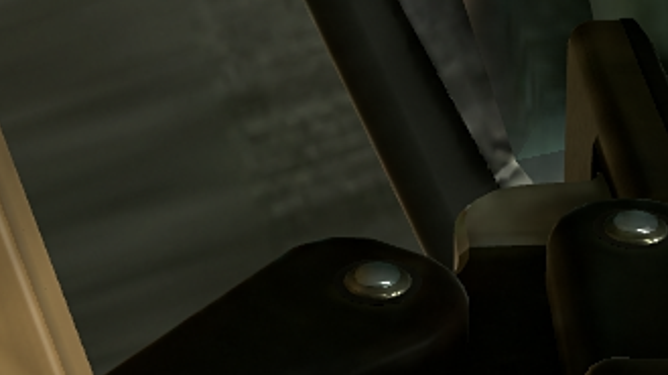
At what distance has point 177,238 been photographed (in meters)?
1.096

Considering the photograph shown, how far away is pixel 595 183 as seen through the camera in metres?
0.141

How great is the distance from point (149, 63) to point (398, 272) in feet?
3.153

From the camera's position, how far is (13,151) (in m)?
1.077

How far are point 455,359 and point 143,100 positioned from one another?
96.7 cm

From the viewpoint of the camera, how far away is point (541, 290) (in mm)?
127

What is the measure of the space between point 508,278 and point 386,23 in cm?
15.4

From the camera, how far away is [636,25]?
0.161 meters

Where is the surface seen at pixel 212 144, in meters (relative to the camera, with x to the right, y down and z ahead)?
(-0.073, -0.025, 1.084)

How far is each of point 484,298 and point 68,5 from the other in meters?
0.954

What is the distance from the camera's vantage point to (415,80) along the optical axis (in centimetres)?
28.2

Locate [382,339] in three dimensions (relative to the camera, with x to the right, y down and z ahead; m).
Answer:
(0.003, 0.009, 0.113)

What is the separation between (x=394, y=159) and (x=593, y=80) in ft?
0.439

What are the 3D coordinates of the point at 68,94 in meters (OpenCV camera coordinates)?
(-0.158, -0.055, 1.071)

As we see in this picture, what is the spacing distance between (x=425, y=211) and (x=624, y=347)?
177 millimetres

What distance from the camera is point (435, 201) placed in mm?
287

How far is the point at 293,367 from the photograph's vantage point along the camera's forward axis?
0.362 feet

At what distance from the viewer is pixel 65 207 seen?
108.7 centimetres
